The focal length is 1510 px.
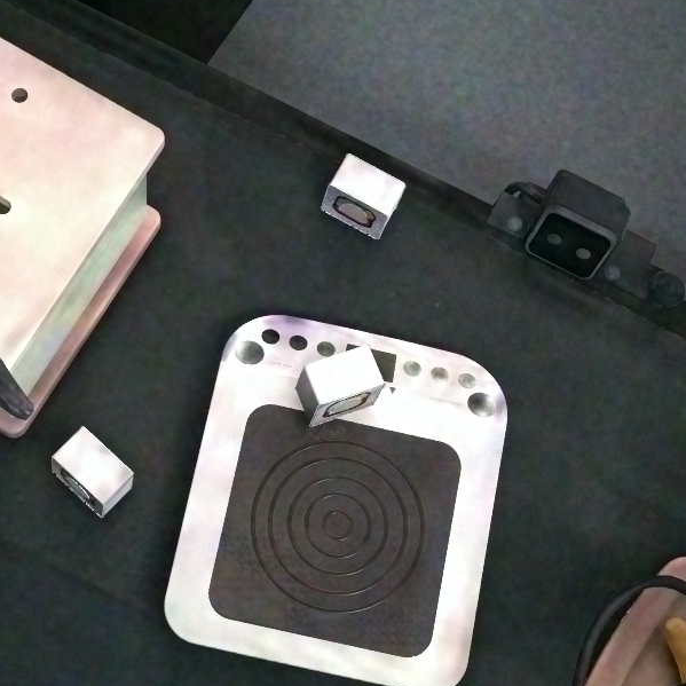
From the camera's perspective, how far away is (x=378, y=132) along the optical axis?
1723 millimetres

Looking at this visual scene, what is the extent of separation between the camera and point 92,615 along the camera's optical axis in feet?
2.528

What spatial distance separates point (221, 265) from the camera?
83.9 cm

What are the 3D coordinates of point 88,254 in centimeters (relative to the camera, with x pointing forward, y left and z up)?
(71.8, 12.1, 4.2)

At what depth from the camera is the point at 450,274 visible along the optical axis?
0.856 m

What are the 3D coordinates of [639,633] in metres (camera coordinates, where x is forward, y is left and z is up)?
(0.794, -0.155, -0.152)

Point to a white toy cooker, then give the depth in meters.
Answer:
(299, 556), 0.762 meters

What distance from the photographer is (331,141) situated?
873 mm

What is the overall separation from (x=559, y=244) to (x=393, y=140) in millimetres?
902

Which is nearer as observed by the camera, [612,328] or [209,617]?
[209,617]

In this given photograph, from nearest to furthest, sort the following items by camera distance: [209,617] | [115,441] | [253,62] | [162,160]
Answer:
[209,617] < [115,441] < [162,160] < [253,62]

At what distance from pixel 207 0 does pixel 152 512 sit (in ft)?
2.928

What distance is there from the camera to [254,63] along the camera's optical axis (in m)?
1.729

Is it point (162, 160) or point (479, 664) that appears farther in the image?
point (162, 160)

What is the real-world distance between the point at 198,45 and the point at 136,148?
3.041ft

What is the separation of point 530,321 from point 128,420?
232mm

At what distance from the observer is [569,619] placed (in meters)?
0.803

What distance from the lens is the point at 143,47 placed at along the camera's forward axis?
2.874 feet
